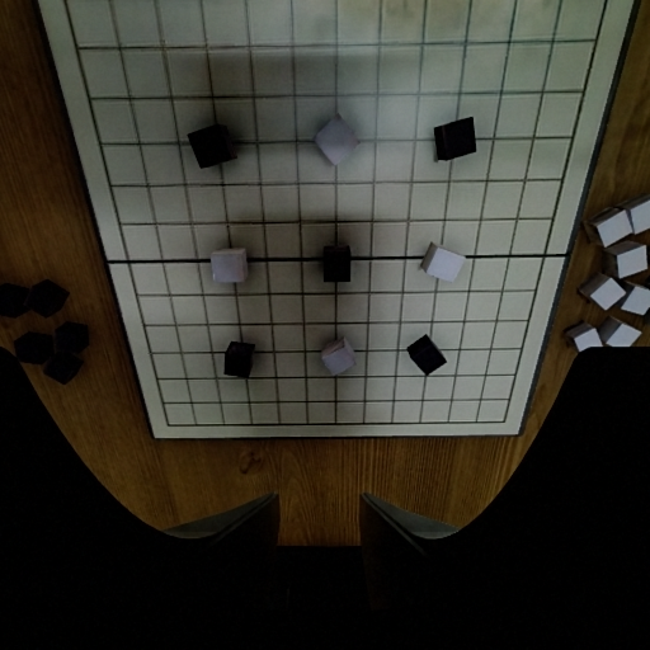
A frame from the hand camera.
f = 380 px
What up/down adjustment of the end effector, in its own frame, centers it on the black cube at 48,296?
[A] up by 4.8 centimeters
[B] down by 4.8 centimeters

A

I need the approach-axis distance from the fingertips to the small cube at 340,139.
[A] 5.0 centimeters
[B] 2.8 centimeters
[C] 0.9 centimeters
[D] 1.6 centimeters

A

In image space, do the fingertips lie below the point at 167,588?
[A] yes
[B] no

B

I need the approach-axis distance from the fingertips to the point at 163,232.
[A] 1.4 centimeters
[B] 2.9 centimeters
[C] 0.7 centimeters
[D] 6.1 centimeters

D

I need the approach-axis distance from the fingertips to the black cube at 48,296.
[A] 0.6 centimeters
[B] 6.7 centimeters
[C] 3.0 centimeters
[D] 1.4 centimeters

B

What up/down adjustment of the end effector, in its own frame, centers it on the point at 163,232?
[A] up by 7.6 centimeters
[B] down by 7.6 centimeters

A

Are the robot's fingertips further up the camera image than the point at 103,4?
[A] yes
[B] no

B

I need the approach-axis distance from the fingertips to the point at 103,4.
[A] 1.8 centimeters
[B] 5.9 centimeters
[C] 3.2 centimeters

B

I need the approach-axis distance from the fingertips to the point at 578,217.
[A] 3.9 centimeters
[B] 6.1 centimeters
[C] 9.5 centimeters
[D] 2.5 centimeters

B

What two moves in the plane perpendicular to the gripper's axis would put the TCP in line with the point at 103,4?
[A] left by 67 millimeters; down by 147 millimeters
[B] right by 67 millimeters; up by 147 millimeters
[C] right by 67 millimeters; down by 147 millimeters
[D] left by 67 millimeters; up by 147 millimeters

D

